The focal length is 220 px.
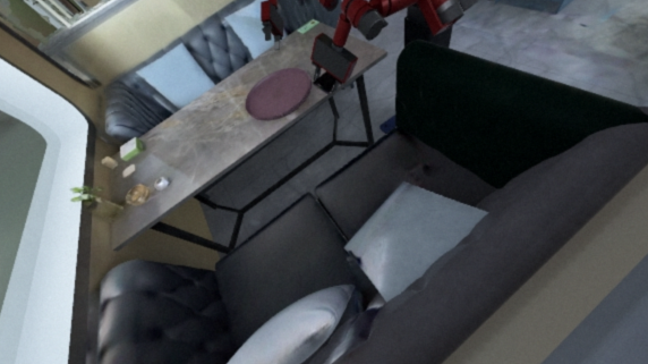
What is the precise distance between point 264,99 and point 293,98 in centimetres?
17.2

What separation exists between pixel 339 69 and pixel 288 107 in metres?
0.349

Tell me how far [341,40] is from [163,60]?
1.684 m

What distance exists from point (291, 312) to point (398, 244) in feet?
1.221

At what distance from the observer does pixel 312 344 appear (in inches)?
19.51

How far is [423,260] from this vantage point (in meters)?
0.625

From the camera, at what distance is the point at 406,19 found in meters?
1.058

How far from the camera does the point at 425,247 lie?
0.645 m

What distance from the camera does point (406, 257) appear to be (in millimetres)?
658

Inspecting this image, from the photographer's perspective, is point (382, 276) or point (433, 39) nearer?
point (382, 276)

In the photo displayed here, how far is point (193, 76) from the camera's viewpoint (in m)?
1.759

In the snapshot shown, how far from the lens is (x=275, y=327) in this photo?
0.566m

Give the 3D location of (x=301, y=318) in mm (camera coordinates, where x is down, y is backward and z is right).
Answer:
(333, -546, -54)

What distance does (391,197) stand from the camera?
3.017ft

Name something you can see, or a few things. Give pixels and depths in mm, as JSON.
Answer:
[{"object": "glass vase", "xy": [104, 206], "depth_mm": 964}, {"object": "light blue cushion", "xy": [180, 78], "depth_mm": 1724}, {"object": "purple round dish", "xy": [276, 92], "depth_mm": 1105}, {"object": "pale blue cushion", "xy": [394, 243], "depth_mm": 717}]

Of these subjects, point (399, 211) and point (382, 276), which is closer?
point (382, 276)

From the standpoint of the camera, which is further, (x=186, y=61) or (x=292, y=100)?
(x=186, y=61)

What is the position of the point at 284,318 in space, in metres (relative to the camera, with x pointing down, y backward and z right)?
(0.359, -0.588, -0.103)
